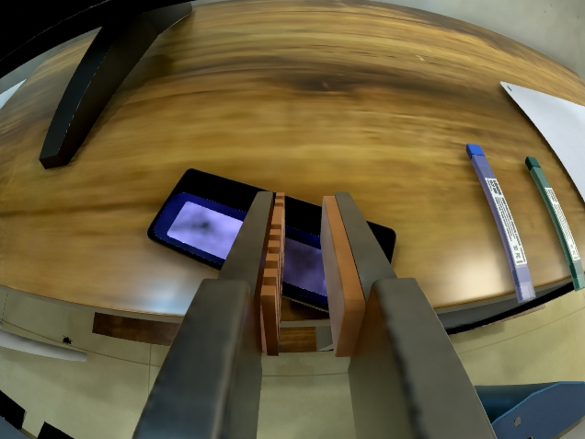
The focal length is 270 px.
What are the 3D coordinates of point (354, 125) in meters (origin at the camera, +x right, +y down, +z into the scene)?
(0.029, -0.044, 0.118)

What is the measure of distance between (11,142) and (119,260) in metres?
0.20

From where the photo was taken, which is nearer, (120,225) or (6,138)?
(120,225)

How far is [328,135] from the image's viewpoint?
115mm

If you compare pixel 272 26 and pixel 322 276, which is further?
pixel 272 26

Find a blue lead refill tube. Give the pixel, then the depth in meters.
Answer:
(513, 255), 0.079 meters

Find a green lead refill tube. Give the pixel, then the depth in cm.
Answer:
(569,255), 7.8 cm

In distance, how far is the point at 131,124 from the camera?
4.89 inches

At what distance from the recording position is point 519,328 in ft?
1.49

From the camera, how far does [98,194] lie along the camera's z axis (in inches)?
3.97

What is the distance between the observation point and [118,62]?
12.6 centimetres

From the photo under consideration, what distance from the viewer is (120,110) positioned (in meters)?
0.13

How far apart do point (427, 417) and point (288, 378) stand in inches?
19.87

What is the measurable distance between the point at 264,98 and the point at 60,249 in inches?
4.82

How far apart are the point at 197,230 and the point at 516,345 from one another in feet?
2.36

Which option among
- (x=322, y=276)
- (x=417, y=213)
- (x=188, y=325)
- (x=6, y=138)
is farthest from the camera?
(x=6, y=138)

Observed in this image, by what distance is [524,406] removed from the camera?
6.90 inches

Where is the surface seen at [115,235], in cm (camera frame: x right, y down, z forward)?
(-7.0, 0.6, 9.1)

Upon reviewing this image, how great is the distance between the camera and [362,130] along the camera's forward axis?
0.12 meters
